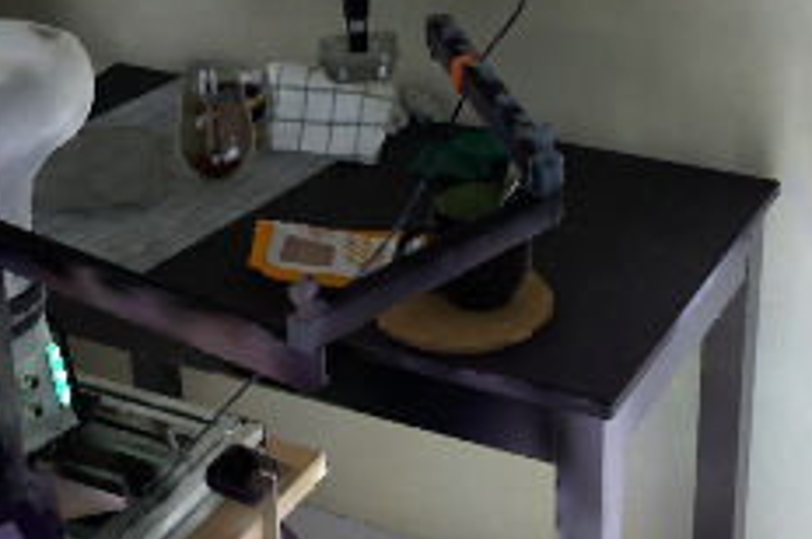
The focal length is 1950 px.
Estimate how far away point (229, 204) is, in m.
2.220
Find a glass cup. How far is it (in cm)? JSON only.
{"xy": [215, 145], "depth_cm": 221.2}
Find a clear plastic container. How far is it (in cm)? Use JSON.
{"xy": [334, 64], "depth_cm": 209.3}
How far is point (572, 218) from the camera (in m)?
2.132
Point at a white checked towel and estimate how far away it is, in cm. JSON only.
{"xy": [302, 117], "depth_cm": 232.1}
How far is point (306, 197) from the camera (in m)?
2.223
